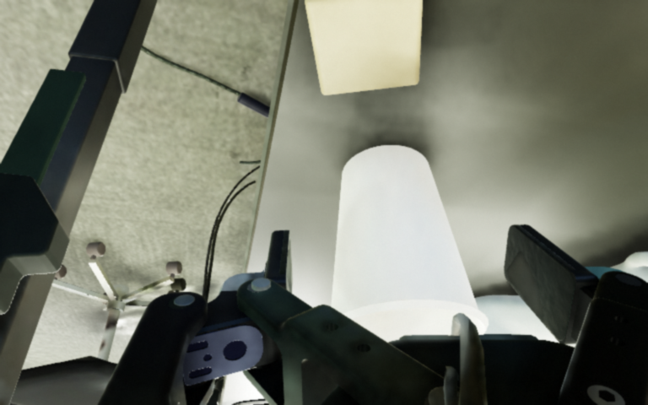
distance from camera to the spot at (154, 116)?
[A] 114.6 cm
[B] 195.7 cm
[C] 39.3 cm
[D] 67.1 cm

A

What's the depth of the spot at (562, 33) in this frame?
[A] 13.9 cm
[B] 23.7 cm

A

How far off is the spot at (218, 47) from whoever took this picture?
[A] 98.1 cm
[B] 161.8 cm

A

